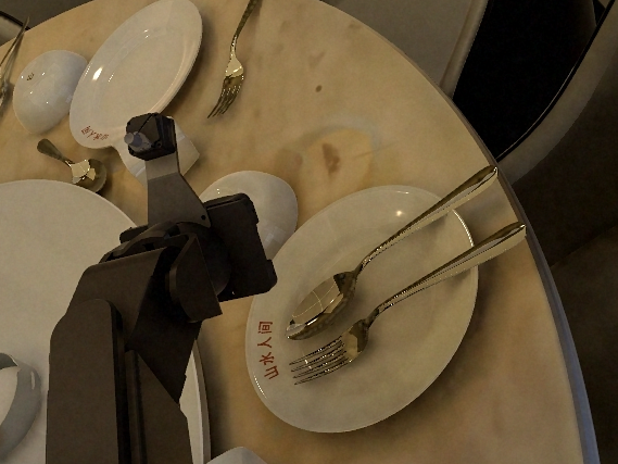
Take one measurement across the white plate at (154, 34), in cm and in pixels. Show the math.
True size ≈ 20.3 cm
Edge pixels: (77, 141), (194, 5)
Size in pixels = √((194 − 77)² + (141 − 5)²) = 179 px
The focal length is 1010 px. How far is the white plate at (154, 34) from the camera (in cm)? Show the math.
Depth = focal length × true size ÷ size in pixels = 1010 × 20.3 ÷ 179 = 114.5 cm
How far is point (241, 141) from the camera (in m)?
0.98
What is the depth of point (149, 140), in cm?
66.8
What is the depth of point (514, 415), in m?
0.65
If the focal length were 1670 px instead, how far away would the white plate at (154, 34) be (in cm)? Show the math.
Depth = focal length × true size ÷ size in pixels = 1670 × 20.3 ÷ 179 = 189.4 cm
